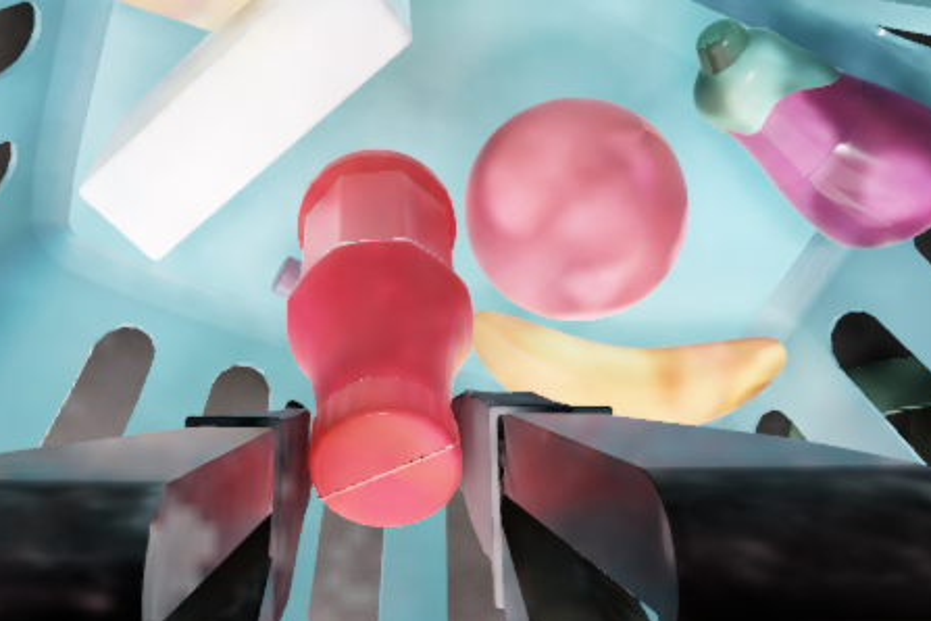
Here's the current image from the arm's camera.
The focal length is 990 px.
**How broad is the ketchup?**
2.9 centimetres

